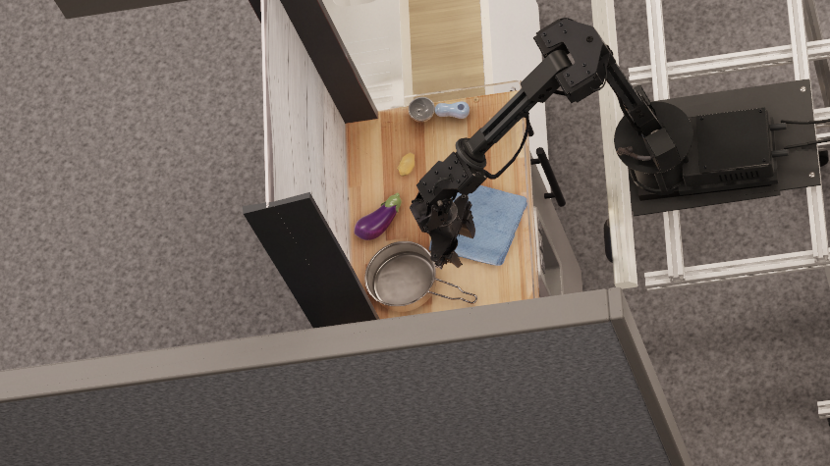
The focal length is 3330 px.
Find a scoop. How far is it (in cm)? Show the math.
Position in the image: (458, 110)
Opposite edges: (408, 109), (469, 109)
Span in the image = 469 − 408 = 61 px
True span ≈ 8.7 cm
Distance = focal length × true span / span in the image = 3330 × 8.7 / 61 = 474.9 cm
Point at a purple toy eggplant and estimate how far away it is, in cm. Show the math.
Position in the image: (372, 221)
Opposite edges: (357, 236), (400, 204)
Span in the image = √((400 − 357)² + (236 − 204)²) = 54 px
True span ≈ 7.4 cm
Distance = focal length × true span / span in the image = 3330 × 7.4 / 54 = 456.3 cm
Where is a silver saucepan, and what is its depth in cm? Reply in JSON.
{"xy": [412, 265], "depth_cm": 451.5}
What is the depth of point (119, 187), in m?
5.37
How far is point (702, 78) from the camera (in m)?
5.23
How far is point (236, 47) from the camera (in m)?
5.43
